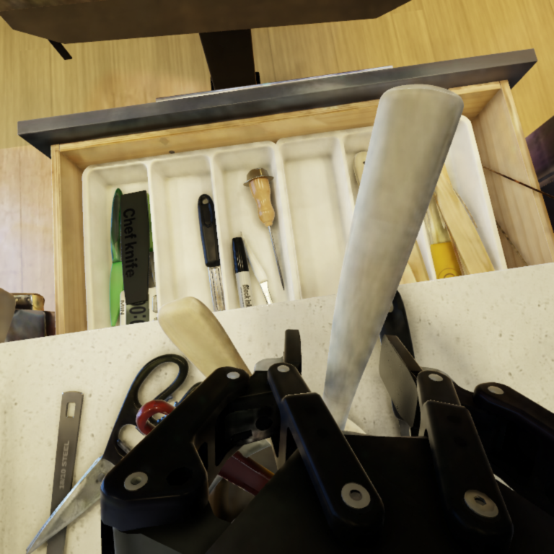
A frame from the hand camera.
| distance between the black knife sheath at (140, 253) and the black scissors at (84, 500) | 30 centimetres |
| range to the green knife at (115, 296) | 47 centimetres |
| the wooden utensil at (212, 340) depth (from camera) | 14 centimetres |
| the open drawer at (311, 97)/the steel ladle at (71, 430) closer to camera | the steel ladle |
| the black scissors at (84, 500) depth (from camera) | 29 centimetres |
